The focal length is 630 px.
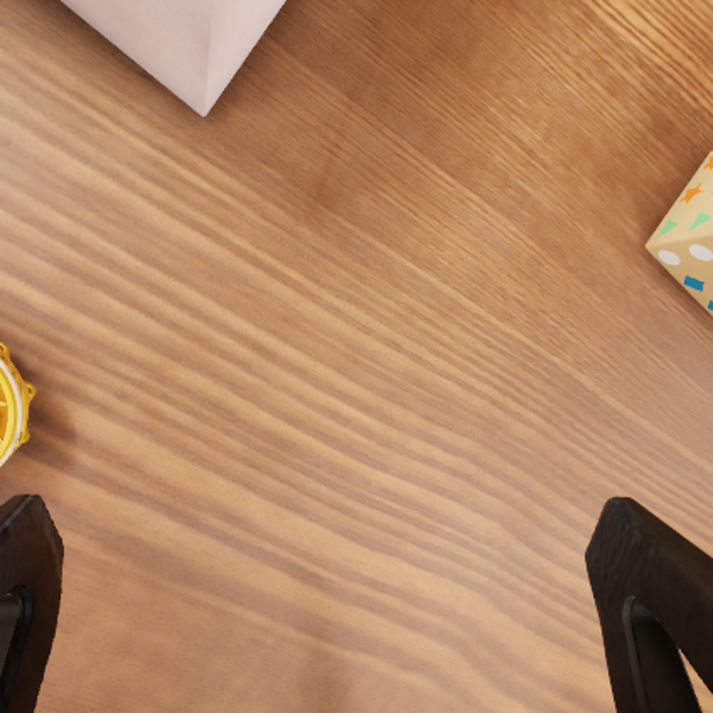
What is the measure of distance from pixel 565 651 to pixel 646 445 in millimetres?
100

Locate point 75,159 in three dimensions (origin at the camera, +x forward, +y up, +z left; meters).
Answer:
(0.216, 0.063, 0.092)

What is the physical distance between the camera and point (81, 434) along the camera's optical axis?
8.58 inches

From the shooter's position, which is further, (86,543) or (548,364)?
(548,364)

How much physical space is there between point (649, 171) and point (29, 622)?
0.895 ft

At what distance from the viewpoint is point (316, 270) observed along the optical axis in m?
0.237

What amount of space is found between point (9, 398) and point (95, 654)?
0.337 ft

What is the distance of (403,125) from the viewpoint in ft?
0.800

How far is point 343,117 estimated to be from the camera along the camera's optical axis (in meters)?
0.238

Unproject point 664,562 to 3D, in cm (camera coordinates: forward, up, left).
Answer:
(7.7, -2.6, -3.9)

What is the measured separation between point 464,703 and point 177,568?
140 millimetres

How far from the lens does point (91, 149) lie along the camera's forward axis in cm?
21.7

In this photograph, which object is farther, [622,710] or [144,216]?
[144,216]

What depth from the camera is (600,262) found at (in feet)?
0.876

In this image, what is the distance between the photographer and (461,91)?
0.249 m

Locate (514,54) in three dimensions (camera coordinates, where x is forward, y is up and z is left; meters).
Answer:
(0.254, 0.110, -0.059)

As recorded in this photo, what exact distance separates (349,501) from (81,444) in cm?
10.1

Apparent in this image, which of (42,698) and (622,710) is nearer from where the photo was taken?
(622,710)

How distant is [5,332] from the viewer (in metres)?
0.211

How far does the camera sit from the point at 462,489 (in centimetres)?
25.5

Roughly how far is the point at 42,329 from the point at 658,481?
0.258 meters
